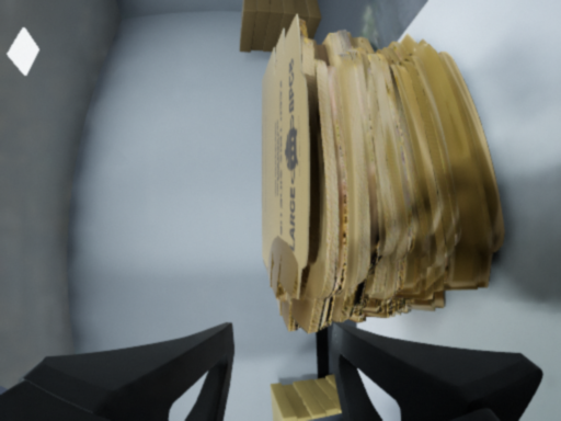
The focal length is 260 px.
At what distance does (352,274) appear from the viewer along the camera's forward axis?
0.504 ft

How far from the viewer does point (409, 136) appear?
0.166 meters

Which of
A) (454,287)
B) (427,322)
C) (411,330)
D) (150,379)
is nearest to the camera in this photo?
(150,379)

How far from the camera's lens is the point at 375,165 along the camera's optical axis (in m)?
0.159

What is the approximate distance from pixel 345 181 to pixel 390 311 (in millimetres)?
121

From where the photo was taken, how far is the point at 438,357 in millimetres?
38

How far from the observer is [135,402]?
28mm

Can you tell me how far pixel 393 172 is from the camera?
0.156 m

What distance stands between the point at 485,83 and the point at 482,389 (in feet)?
0.637

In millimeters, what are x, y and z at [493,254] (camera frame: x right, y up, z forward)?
(145, -30, 136)

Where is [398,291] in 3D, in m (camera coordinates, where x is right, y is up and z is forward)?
(0.082, -0.056, 0.166)

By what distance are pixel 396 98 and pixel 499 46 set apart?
0.091 meters

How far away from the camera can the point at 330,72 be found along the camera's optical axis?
16.0 cm

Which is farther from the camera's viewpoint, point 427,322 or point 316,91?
point 427,322

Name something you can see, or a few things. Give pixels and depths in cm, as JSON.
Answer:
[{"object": "single brown box blank", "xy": [282, 116], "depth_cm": 21.7}]

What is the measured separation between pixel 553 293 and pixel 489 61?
0.507ft

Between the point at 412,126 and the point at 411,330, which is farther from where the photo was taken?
the point at 411,330

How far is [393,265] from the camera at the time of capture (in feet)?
0.534
